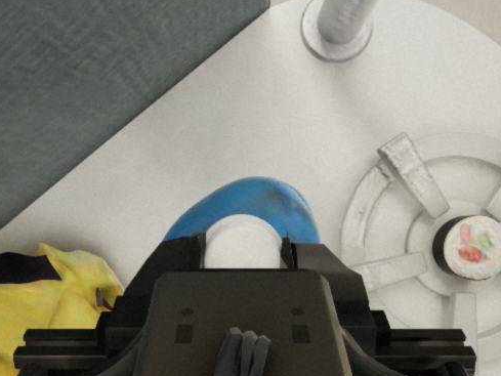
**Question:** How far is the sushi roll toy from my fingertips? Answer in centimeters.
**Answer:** 17.6 cm

